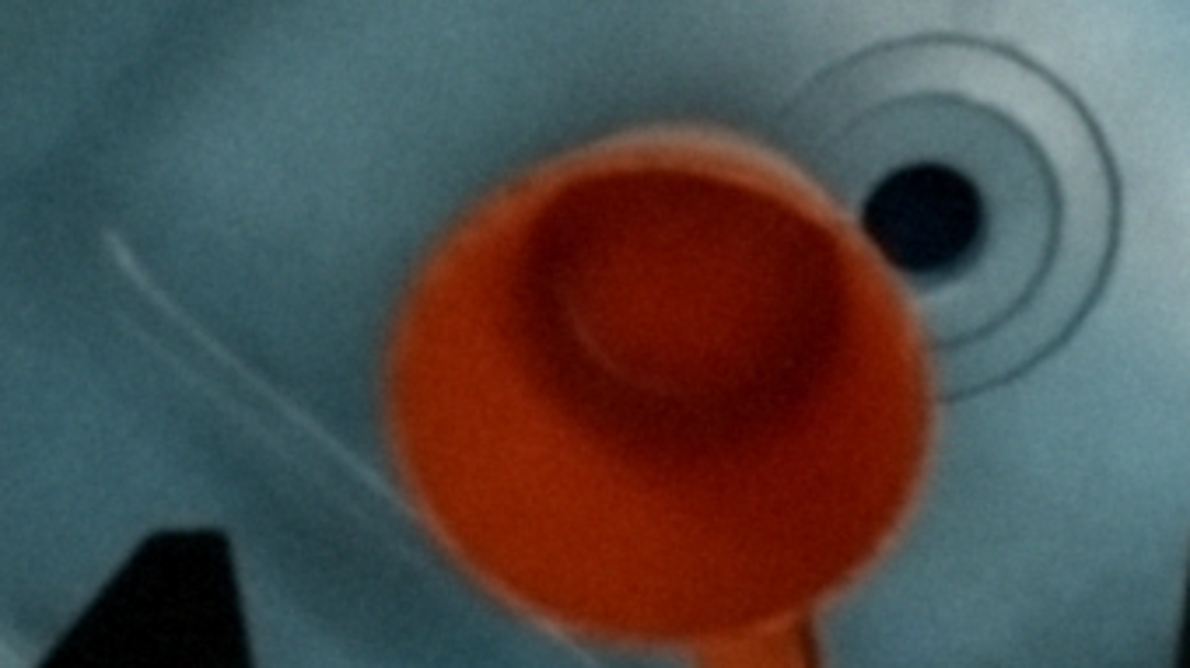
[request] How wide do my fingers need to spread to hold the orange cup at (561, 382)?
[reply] 5.5cm
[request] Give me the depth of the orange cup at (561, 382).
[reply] 17.7cm
